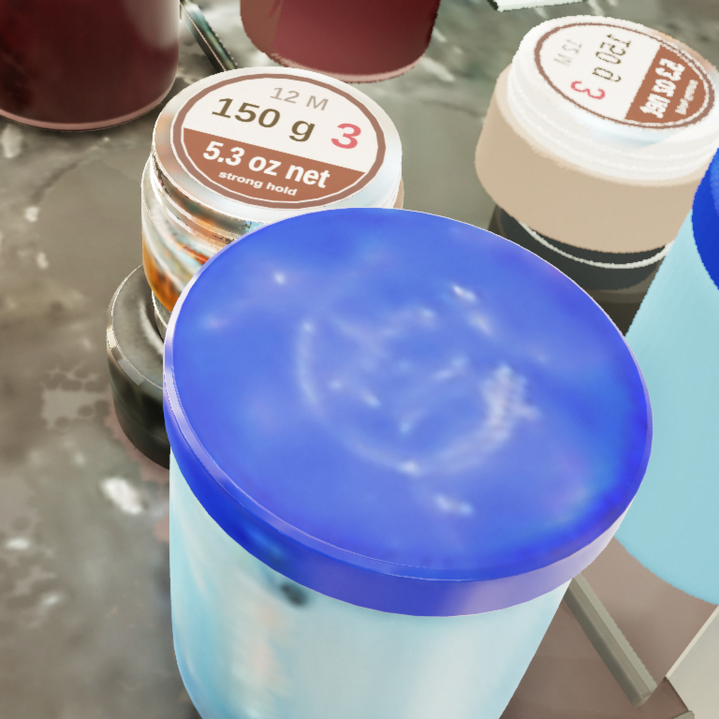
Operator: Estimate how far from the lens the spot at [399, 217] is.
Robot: The camera is 296 mm from the spot at [399, 217].
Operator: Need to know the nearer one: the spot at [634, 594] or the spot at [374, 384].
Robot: Should be the spot at [374, 384].
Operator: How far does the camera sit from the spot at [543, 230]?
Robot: Estimated at 344 mm.
